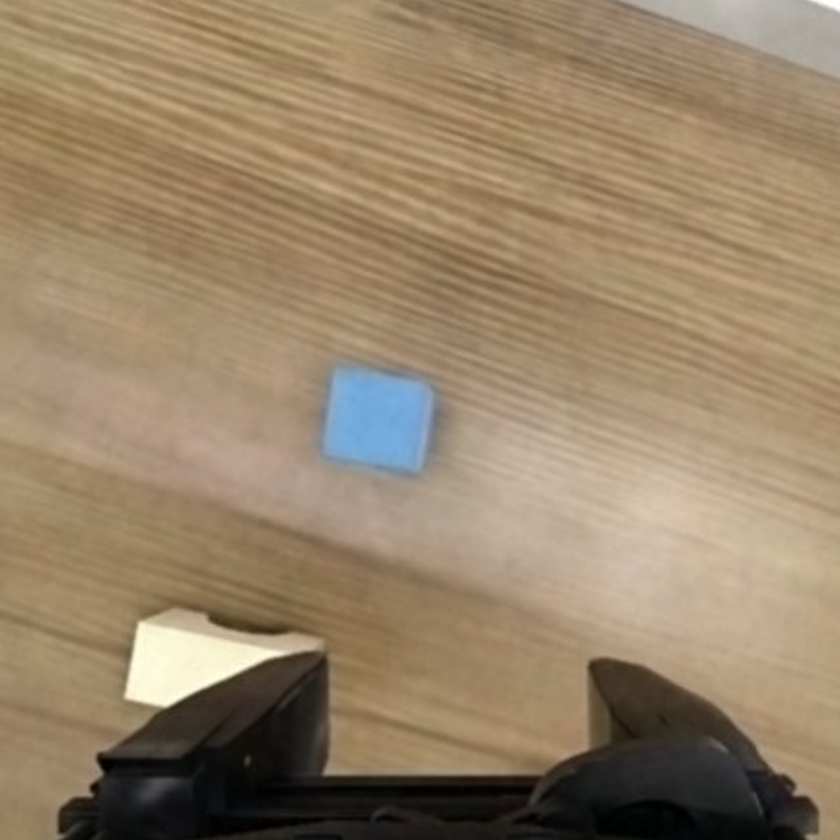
How wide does the blue cube seen at (370, 422) measure?
A. 1.5 centimetres
B. 3.1 centimetres
B
Camera-to-blue cube seen at (370, 422) range?
A. 9.7 centimetres
B. 20.0 centimetres
B
